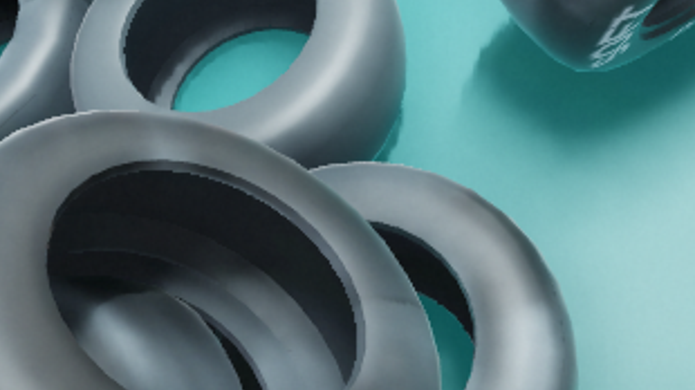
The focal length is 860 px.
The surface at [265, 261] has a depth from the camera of 100 millimetres.
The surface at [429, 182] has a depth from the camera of 104 millimetres.
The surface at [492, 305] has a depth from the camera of 95 millimetres.
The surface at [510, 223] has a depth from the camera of 101 millimetres.
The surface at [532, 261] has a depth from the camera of 98 millimetres.
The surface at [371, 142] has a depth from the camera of 123 millimetres.
